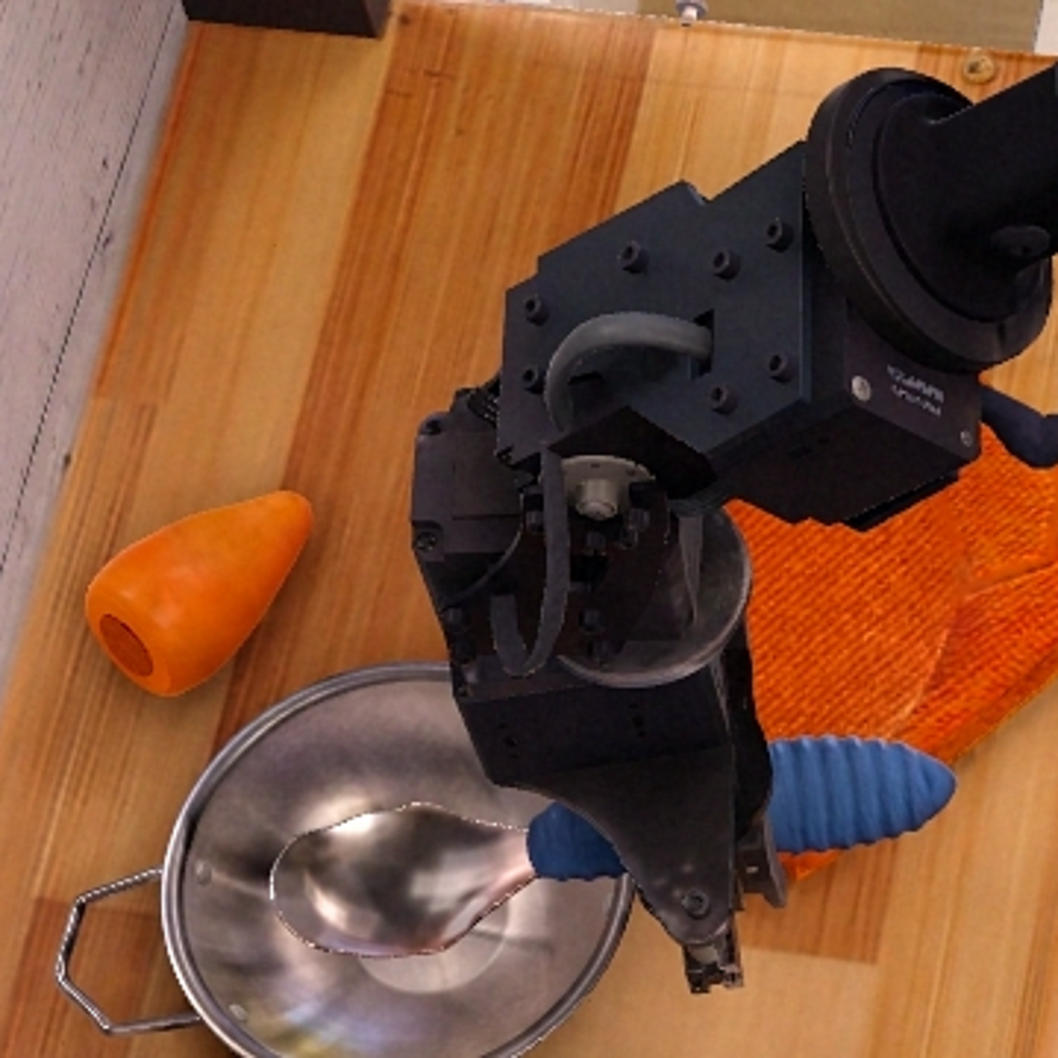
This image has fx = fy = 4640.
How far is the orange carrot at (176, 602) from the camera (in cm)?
100.4
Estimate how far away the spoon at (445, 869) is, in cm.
97.5
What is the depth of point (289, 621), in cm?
100.7
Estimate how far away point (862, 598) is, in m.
0.980
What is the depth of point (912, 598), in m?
0.977
